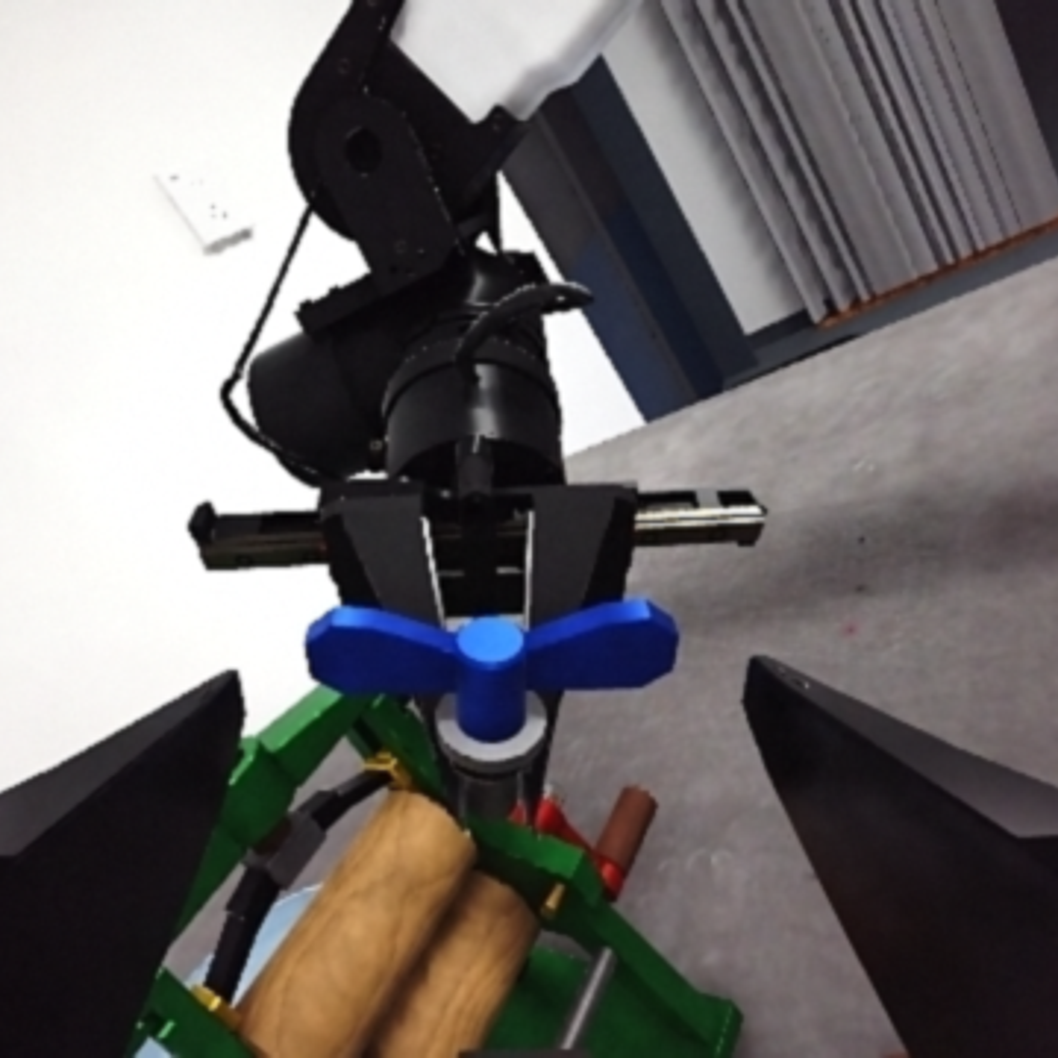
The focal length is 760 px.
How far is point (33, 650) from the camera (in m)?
0.61
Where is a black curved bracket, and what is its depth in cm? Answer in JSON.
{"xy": [260, 874], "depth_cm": 23.2}
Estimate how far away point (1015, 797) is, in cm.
8.1
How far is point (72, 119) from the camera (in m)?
0.77
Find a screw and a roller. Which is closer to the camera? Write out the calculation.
Screw: pixel (395, 656), depth ≈ 14.8 cm
Roller: pixel (348, 944), depth ≈ 23.4 cm
Depths: 14.8 < 23.4
Closer to the camera: screw
